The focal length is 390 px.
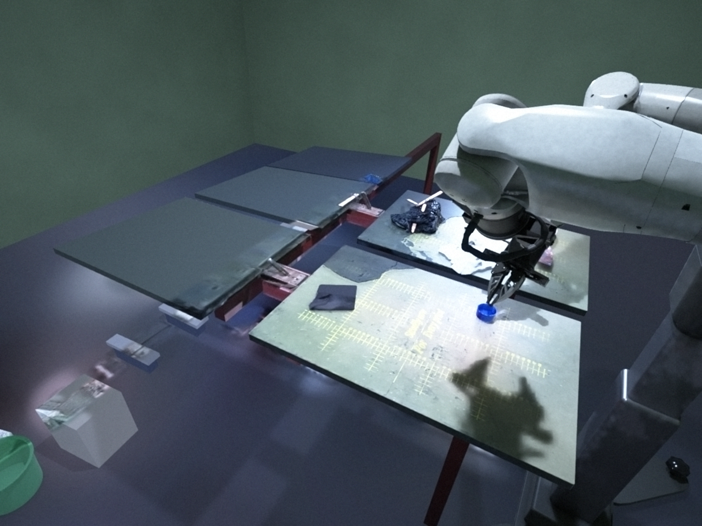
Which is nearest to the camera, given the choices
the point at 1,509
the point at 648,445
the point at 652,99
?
the point at 652,99

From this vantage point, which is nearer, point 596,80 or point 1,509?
point 596,80

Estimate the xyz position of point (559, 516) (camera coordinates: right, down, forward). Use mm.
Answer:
(605, 739, 1129)

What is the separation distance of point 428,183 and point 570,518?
5.651 ft

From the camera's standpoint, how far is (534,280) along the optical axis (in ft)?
2.667

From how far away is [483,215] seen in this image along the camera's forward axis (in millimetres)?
482

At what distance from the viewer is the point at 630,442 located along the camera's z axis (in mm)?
920

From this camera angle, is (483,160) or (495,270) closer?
(483,160)

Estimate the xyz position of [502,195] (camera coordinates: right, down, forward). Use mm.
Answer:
(173, -77, 446)

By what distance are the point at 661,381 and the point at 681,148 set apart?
748mm

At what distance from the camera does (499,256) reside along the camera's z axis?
500mm

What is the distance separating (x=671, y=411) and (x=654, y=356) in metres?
0.136

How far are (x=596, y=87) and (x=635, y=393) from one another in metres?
0.700

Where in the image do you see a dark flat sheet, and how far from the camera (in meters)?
(326,292), 0.897 meters

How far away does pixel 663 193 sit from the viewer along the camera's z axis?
29.9cm

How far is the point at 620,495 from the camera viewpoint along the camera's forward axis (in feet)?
4.161

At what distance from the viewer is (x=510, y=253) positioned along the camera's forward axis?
0.500 metres

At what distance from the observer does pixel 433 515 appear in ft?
3.833
